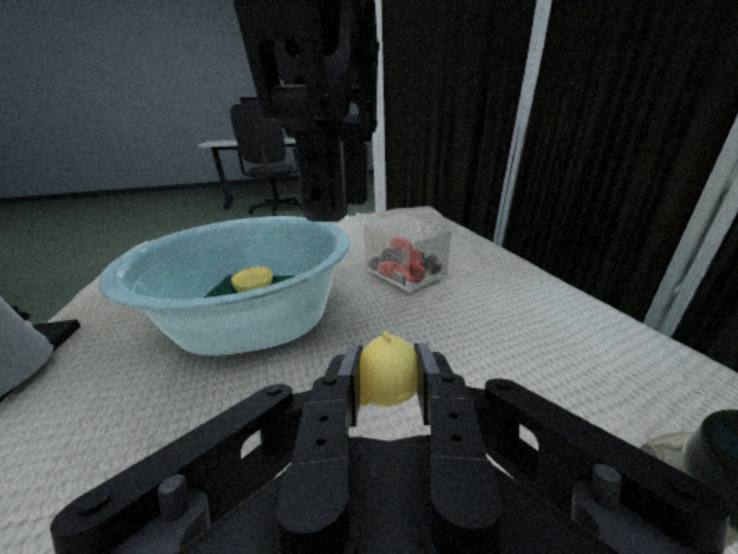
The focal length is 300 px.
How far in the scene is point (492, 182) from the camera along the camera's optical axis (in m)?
0.88

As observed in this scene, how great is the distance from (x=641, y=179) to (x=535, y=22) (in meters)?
0.49

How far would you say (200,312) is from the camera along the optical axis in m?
0.28

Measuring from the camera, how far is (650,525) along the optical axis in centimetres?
5.7

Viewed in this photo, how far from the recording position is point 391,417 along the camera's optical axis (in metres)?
0.25

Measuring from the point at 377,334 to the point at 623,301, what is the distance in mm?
595

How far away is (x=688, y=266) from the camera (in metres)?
0.48

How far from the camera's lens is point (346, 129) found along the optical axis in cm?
18.9

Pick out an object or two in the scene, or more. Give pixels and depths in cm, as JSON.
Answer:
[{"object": "yellow toy duck", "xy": [380, 364], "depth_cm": 13.2}, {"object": "clear plastic box", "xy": [405, 251], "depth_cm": 40.6}, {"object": "light blue basin", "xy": [157, 274], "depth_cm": 38.3}]

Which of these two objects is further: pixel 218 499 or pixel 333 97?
pixel 333 97

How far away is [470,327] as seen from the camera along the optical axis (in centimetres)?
35.4

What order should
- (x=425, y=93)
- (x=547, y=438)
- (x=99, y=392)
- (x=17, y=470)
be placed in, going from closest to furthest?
(x=547, y=438), (x=17, y=470), (x=99, y=392), (x=425, y=93)

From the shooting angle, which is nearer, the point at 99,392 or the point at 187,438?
the point at 187,438

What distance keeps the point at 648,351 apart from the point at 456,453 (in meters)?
0.37

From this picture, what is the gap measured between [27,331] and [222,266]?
0.658ft

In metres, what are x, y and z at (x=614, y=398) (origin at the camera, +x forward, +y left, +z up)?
(0.253, -0.221, -0.109)

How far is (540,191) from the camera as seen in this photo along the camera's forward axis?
78.1 centimetres

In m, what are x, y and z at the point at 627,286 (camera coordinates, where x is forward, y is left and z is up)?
(0.592, -0.547, -0.019)
